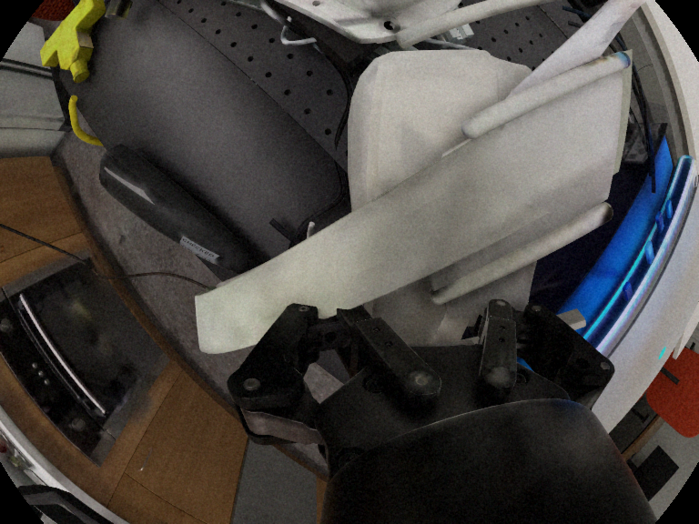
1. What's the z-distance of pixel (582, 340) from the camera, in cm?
8.4
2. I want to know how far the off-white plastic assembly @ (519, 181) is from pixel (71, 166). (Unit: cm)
163.5
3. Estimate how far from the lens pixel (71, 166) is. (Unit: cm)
79.7
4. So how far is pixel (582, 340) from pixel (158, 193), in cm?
29.0
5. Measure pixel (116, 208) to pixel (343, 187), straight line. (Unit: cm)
122.0
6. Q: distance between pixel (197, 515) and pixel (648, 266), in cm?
127.6
